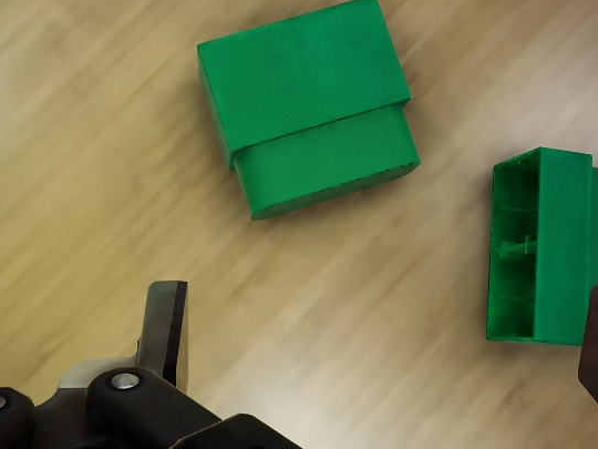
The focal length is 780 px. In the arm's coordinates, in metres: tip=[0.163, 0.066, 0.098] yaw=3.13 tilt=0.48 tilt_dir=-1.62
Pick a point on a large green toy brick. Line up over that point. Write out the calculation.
Large green toy brick: pixel (292, 78)
Spot straight below the gripper: (318, 320)
Gap right in the image ≈ -0.013 m
Gap up in the image ≈ 0.078 m
Image right, in the arm's axes = (cos(yaw), sin(yaw)) = (cos(3.13), sin(3.13)) = (-1.000, 0.012)
Image up, in the arm's axes = (-sin(yaw), cos(yaw)) = (-0.012, -1.000)
Move = gap right × image right + gap up × image up = -0.013 × (-1.000, 0.012) + 0.078 × (-0.012, -1.000) = (0.012, -0.078) m
Goal = tip + move = (0.163, 0.066) + (0.012, -0.078) = (0.175, -0.012) m
Distance to move = √(0.012² + (-0.078)²) = 0.079 m
Lined up before moving (within 0.02 m)? 0.079 ≥ 0.02, so no
